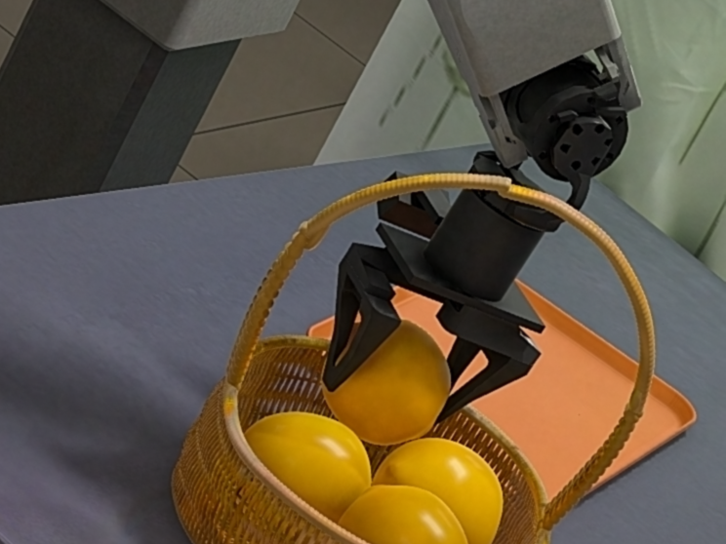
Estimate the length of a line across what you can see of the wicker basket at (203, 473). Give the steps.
Real size ≈ 23.8 cm
Edge pixels: (253, 298), (569, 510)
Apparent size = √((569 - 253)² + (510 - 298)²) = 381 px
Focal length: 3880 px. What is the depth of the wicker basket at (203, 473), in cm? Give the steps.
Depth = focal length × real size / apparent size = 3880 × 23.8 / 381 = 242.4 cm
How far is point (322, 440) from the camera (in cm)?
235.4
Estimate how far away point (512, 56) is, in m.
2.296
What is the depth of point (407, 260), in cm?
236.3
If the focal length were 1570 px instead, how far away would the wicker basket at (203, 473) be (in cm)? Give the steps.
Depth = focal length × real size / apparent size = 1570 × 23.8 / 381 = 98.1 cm
